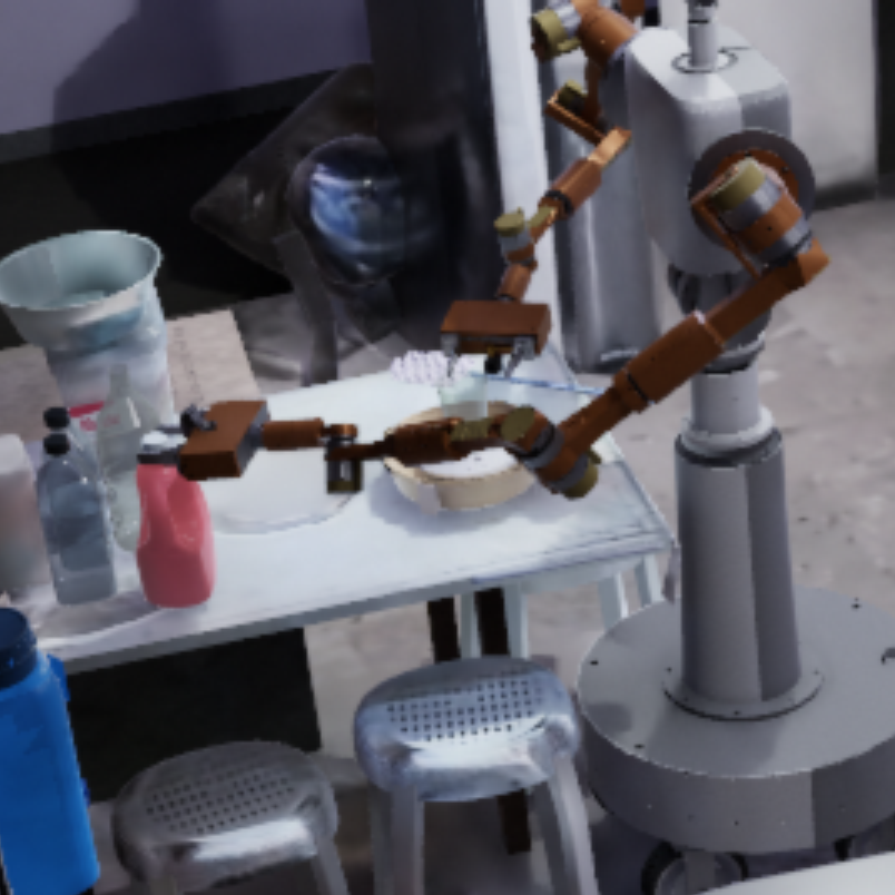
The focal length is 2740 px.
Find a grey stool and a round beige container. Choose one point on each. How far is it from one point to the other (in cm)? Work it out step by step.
Grey stool: at (192, 816), depth ≈ 401.9 cm
Round beige container: at (429, 495), depth ≈ 406.9 cm
Offset in the image plane ≈ 58.8 cm
Depth offset = 406.9 − 401.9 = 5.0 cm
Total distance = √(offset in the image plane² + depth offset²) = √(58.8² + 5.0²) = 59.0 cm
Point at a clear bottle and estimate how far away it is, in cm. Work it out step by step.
Pixel: (65, 499)
Opposite edges: (60, 457), (89, 604)
Size in pixels = √((89 − 60)² + (604 − 457)²) = 150 px
Actual size ≈ 23.0 cm
Distance = focal length × actual size ÷ size in pixels = 2740 × 23.0 ÷ 150 = 420.1 cm
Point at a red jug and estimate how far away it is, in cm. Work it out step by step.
Pixel: (168, 579)
Opposite edges: (141, 535), (213, 535)
Size in pixels = 213 − 141 = 72 px
Actual size ≈ 10.5 cm
Distance = focal length × actual size ÷ size in pixels = 2740 × 10.5 ÷ 72 = 399.6 cm
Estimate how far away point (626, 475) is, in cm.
413.0
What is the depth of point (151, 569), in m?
3.94
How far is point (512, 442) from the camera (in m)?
3.53
